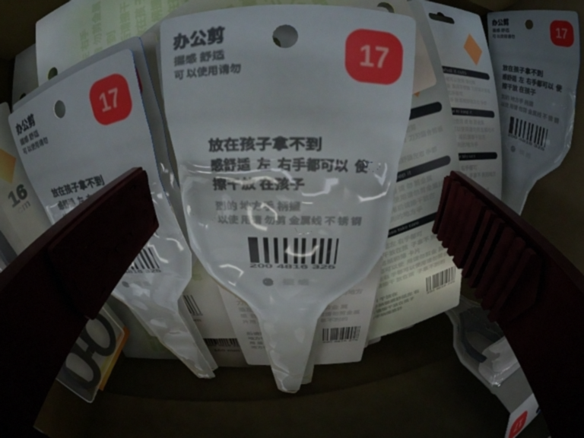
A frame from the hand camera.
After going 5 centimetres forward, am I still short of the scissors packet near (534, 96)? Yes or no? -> Yes
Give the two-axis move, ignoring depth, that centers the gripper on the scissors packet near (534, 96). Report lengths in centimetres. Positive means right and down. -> [16.4, -5.0]
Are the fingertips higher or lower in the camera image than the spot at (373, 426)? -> Higher
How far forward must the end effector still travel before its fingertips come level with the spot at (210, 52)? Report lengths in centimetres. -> 1.7
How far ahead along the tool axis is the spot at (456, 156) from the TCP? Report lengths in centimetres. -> 5.6
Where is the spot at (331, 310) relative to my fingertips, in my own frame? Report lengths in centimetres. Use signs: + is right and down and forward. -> [2.1, 8.7, 3.1]
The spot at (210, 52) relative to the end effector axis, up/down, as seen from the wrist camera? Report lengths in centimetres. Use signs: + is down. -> -4.4
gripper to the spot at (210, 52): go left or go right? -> left
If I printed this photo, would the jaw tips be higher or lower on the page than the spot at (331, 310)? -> Higher
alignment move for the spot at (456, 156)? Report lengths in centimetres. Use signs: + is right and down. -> [8.9, -0.2]
